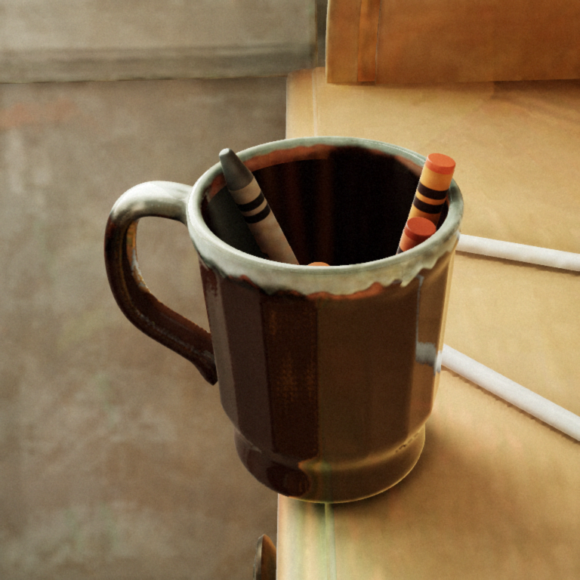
Operator: Pixel x=241, y=168 vs the white hanger seen at x=518, y=396, which is nearer the lens?
Robot: Pixel x=241, y=168.
Operator: Not the pixel distance, the real one: how far is the grey crayon seen at x=273, y=237 from the dark brown mug seen at x=329, y=424?
Robot: 0.06 m.
Operator: What's the distance between the white hanger seen at x=518, y=396 and the orange crayon seen at x=433, y=181?
Robot: 0.09 m.
Operator: What's the camera's distance to pixel x=335, y=32?
Robot: 0.55 m.
Operator: Estimate, in the real 3D scene, the distance from pixel x=241, y=168 to pixel x=529, y=528.
Robot: 0.13 m.
